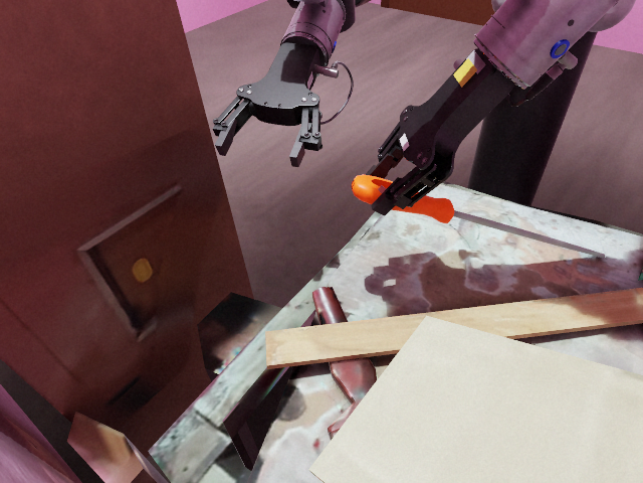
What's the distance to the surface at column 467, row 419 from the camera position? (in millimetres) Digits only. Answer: 171
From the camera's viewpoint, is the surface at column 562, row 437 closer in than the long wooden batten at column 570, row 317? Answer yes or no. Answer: yes
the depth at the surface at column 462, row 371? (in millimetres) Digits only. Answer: 191
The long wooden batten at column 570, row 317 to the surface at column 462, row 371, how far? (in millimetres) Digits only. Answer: 293
